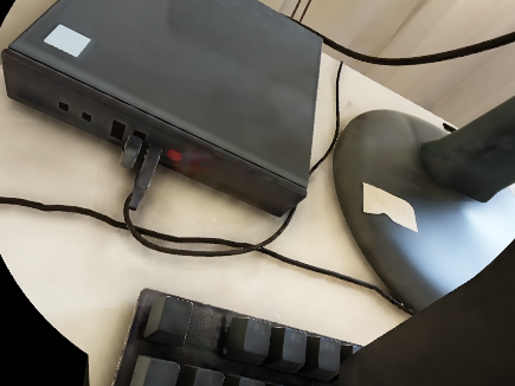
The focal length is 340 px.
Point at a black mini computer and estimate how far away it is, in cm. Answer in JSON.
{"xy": [103, 43], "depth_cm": 19.9}
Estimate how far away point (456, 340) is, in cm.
5.1
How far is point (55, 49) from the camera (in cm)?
18.3
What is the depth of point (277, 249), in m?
0.222
